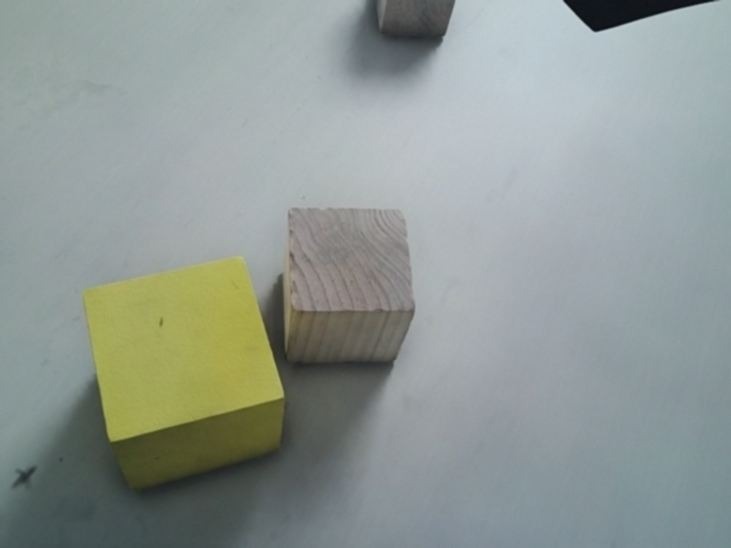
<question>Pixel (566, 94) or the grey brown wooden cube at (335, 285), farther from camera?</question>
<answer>pixel (566, 94)</answer>
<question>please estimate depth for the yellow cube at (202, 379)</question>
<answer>about 10.4 in</answer>
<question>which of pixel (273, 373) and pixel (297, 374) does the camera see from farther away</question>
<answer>pixel (297, 374)</answer>
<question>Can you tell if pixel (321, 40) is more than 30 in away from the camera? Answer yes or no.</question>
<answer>no</answer>
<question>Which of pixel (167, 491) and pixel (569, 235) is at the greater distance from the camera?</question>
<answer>pixel (569, 235)</answer>
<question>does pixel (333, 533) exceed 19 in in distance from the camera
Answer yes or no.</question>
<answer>no</answer>
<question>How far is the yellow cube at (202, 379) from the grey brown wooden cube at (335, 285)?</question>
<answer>about 2.6 in</answer>
